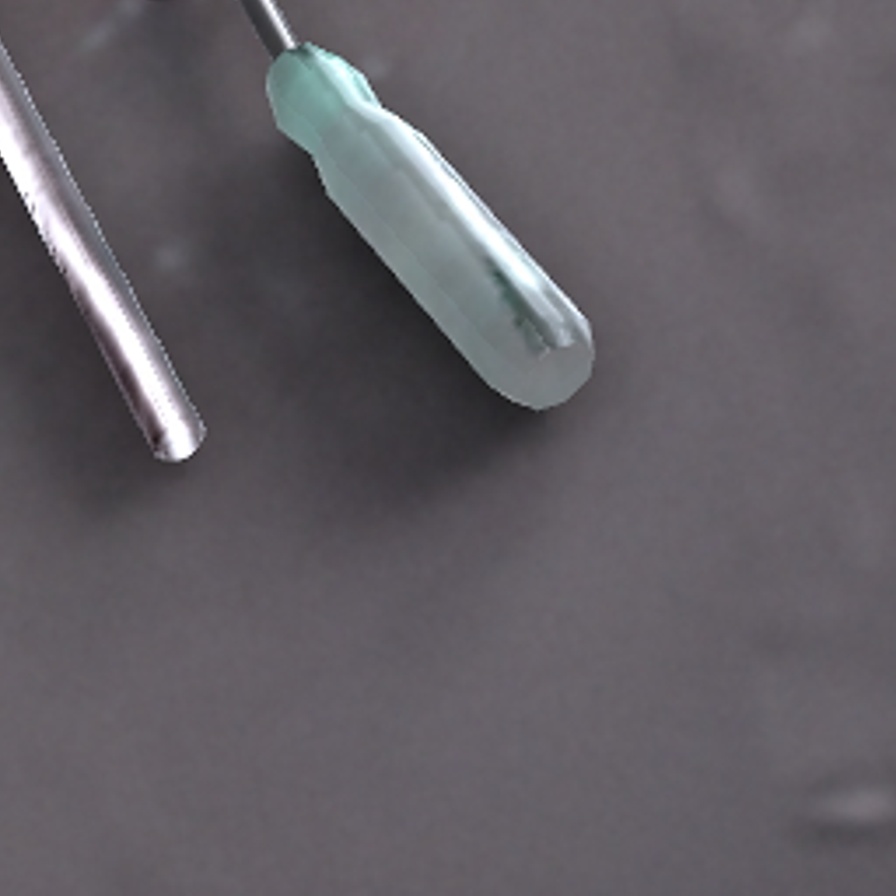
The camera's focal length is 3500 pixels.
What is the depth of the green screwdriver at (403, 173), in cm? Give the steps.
True span ≈ 1.6 cm
Opposite edges: (350, 221), (433, 147)
Span in the image = √((433 − 350)² + (221 − 147)²) = 111 px
Distance from the camera = focal length × true span / span in the image = 3500 × 1.6 / 111 = 50.5 cm
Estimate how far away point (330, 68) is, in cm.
51.2
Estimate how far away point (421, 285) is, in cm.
48.8
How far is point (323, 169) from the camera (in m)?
0.51
